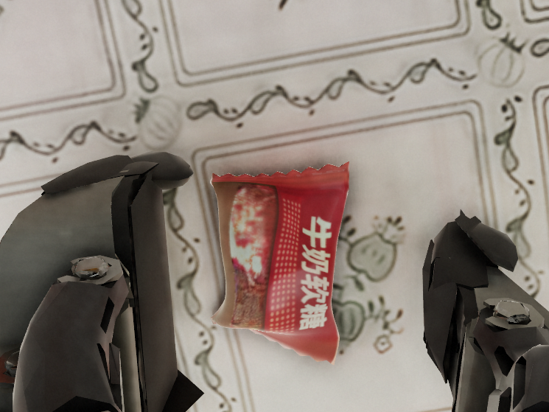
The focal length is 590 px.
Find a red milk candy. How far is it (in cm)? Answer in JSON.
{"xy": [268, 246], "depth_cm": 13.8}
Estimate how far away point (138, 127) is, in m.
0.150
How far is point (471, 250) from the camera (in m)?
0.121
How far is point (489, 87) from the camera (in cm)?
14.7
